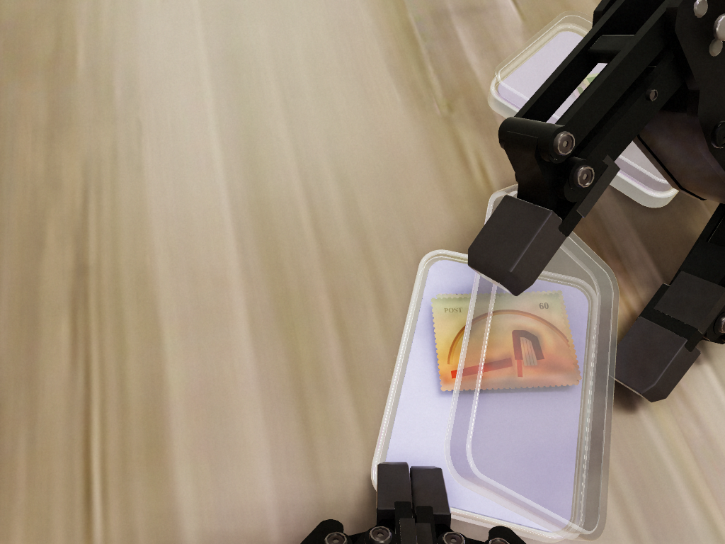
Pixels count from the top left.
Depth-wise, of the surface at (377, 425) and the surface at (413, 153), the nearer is the surface at (377, 425).
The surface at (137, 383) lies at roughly 0.199 metres from the camera.
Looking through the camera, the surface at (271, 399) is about 0.196 metres away.
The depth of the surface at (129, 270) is 0.219 metres.
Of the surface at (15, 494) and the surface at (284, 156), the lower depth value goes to the surface at (15, 494).
